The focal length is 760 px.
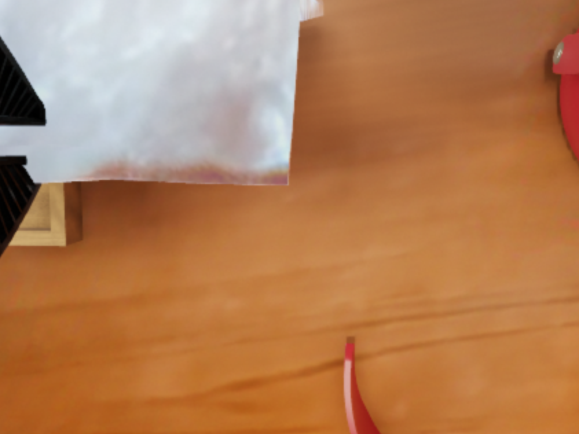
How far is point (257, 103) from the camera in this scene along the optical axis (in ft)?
0.617

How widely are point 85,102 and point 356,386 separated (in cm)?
27.1

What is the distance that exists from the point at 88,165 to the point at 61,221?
0.231 meters

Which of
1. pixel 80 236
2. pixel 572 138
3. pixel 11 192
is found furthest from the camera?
pixel 80 236

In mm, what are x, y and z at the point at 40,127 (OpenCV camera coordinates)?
(-63, -23, 191)

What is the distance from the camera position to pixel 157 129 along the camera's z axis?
18.8 cm

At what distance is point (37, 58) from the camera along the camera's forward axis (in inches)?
7.46

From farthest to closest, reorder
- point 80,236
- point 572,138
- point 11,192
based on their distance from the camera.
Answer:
point 80,236 > point 572,138 > point 11,192

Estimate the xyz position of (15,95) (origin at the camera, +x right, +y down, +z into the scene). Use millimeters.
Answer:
(-64, -28, 177)

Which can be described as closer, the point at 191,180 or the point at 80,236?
the point at 191,180

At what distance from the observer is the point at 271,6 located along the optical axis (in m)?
0.189

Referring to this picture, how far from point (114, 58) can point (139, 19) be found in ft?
0.037

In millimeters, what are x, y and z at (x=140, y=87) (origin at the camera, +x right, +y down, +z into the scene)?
(-37, -32, 188)

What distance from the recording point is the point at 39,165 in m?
0.180

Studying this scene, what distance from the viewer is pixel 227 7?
18.8 cm

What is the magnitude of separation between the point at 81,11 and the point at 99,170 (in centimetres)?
4.0

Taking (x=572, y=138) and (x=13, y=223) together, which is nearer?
(x=13, y=223)

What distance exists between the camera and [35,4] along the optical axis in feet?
0.621

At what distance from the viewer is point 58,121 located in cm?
19.1

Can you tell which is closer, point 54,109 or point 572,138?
point 54,109

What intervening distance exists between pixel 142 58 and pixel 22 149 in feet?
0.119

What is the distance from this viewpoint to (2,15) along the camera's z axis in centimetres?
19.0

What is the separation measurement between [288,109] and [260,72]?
0.037ft
